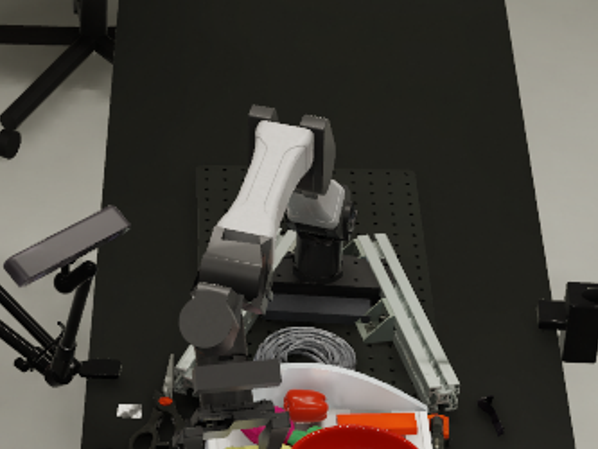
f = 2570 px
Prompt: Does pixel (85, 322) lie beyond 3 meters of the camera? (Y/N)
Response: Y

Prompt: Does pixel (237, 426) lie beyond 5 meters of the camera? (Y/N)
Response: N

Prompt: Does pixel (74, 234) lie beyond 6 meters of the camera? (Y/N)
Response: N

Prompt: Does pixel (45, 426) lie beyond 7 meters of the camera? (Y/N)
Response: N

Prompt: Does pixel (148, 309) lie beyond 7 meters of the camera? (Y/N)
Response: N

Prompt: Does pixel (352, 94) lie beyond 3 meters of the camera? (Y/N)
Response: Y

